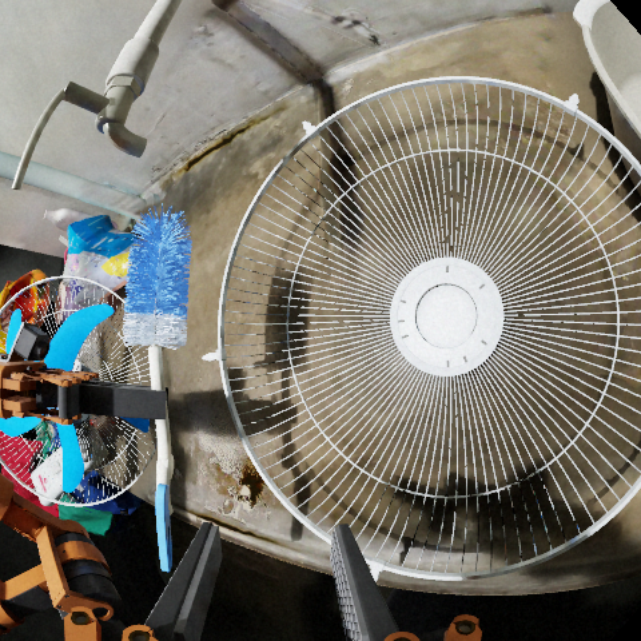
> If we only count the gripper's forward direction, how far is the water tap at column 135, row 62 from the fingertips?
1.6 centimeters
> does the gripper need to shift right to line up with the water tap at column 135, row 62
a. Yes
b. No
b. No
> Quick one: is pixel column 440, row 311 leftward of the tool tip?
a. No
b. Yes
a. No
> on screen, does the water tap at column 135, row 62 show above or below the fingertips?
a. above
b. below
a. above
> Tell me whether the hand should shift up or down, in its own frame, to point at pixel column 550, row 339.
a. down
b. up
b. up
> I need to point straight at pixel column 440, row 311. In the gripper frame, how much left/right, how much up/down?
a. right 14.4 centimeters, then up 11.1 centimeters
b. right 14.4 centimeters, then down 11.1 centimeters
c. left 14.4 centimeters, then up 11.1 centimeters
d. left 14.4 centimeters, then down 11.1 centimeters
a. right 14.4 centimeters, then up 11.1 centimeters
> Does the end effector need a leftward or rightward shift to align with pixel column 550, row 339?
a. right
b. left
a. right
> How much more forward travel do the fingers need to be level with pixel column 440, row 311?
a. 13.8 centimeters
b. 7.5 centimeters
a. 13.8 centimeters
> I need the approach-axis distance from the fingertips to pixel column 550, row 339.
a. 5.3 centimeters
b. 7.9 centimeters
b. 7.9 centimeters
